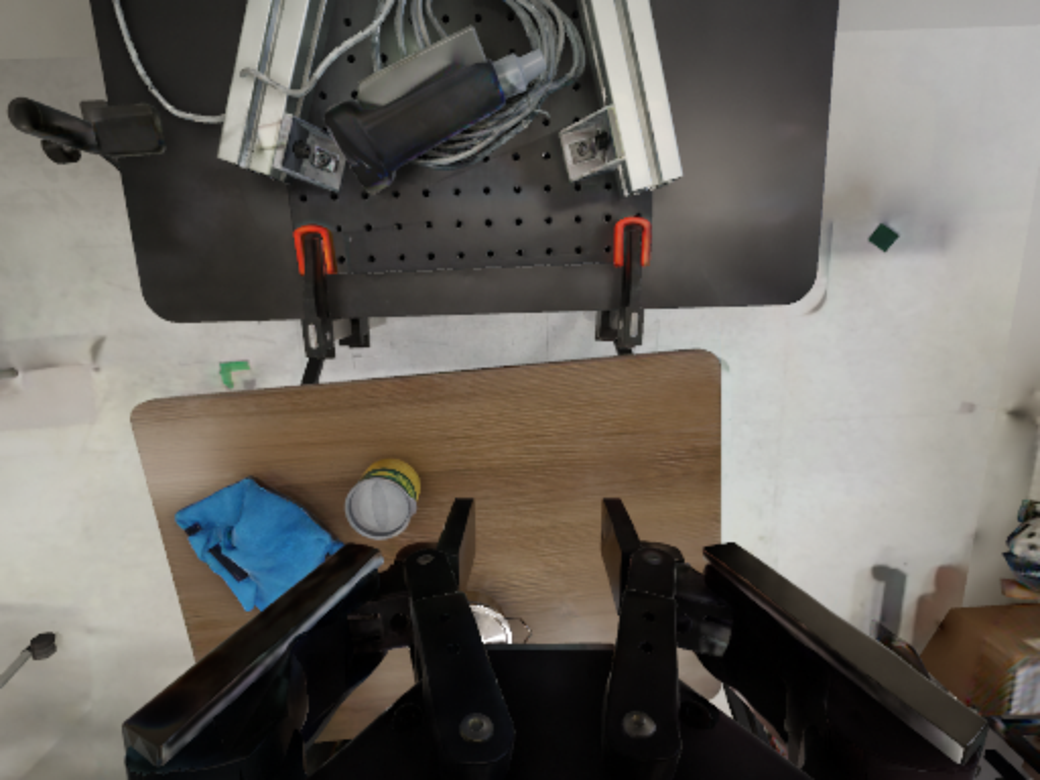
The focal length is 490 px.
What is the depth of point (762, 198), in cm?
42.2
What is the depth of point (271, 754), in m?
0.079
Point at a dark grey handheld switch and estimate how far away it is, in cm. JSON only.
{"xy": [417, 112], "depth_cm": 34.3}
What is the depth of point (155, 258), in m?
0.420
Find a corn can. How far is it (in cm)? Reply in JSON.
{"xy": [407, 472], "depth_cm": 51.7}
